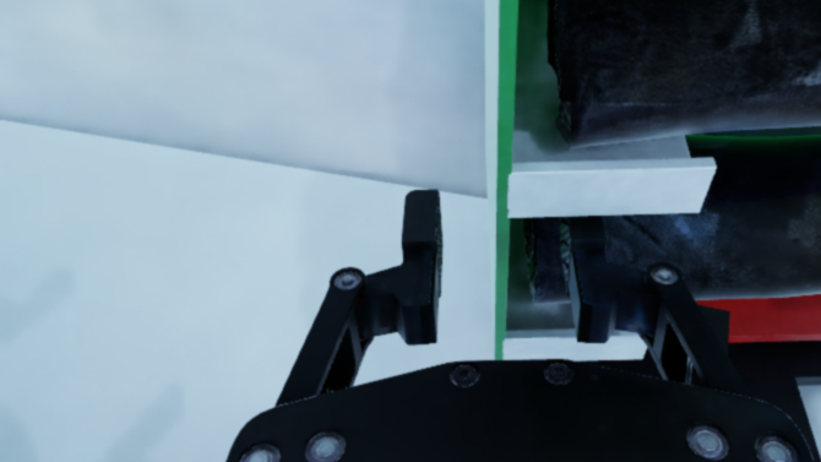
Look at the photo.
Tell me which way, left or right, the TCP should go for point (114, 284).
That's left.

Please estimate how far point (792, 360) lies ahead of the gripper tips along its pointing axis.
Approx. 80mm.

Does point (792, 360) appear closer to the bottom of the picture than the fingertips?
Yes.

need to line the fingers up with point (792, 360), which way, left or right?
I'm going with right.

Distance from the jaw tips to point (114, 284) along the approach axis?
129mm.

